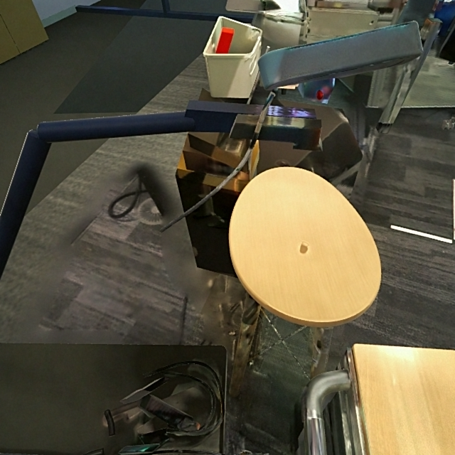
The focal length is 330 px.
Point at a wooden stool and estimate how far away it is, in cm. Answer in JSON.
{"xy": [291, 217], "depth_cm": 74.6}
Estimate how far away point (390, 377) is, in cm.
40.8
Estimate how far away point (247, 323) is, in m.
0.822
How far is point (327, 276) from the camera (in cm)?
63.4
